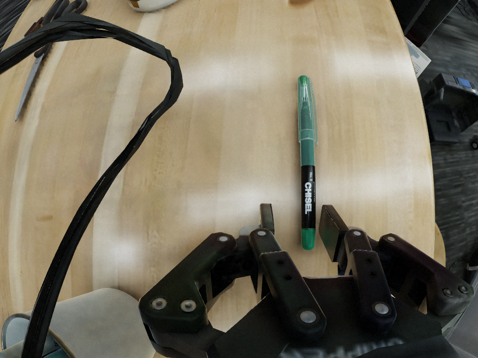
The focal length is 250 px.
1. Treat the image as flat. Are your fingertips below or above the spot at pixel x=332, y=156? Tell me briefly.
The fingertips appear below the spot at pixel x=332, y=156 in the image.
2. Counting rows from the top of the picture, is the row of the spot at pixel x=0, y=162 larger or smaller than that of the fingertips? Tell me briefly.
The row number is smaller for the spot at pixel x=0, y=162.
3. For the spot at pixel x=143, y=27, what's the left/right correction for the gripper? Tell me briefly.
142 millimeters left or so.
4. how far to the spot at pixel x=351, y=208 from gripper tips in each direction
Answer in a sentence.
Move 45 millimeters right, 1 millimeter up and 9 millimeters forward.
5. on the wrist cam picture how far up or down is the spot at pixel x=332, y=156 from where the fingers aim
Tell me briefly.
A correction of 35 millimeters up.
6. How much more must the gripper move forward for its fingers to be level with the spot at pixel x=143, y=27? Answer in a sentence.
It's 105 millimeters.
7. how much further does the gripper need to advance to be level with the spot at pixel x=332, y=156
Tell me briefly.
About 29 millimeters.
